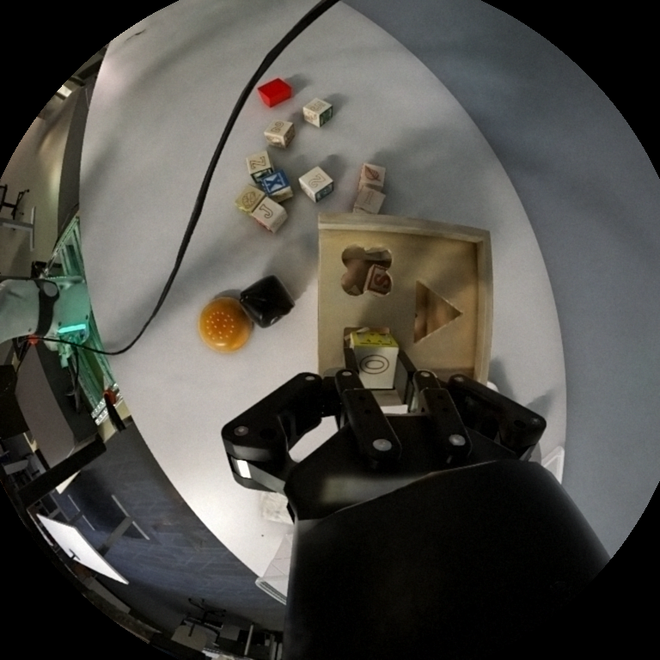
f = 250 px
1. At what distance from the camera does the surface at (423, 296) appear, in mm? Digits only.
295
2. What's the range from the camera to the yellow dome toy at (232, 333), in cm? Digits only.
29.5
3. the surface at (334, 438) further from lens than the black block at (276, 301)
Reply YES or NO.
NO
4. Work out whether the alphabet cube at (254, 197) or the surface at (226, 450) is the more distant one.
alphabet cube at (254, 197)
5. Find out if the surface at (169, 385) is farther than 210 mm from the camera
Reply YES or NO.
YES
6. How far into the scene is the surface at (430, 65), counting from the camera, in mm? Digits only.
255
